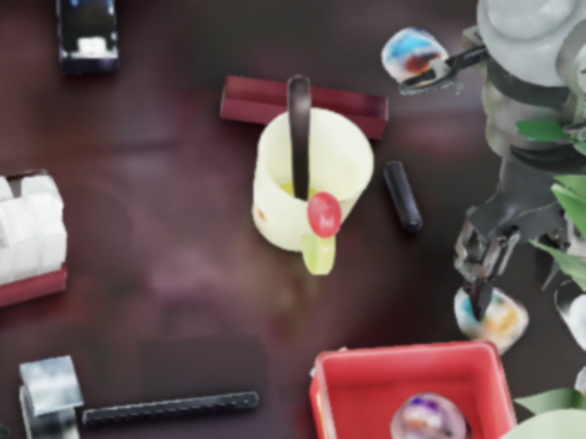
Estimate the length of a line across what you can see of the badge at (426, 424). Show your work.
Physical size ≈ 6.5 cm
Edges: (390, 424), (469, 424)
Size in the image = 469 − 390 = 79 px
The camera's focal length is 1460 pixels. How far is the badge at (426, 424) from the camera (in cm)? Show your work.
Distance from the camera = focal length × physical size / size in the image = 1460 × 6.5 / 79 = 120.1 cm
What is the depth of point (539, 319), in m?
1.24
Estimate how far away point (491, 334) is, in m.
1.22
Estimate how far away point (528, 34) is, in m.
0.94
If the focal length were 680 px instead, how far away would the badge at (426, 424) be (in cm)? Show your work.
Distance from the camera = focal length × physical size / size in the image = 680 × 6.5 / 79 = 55.9 cm
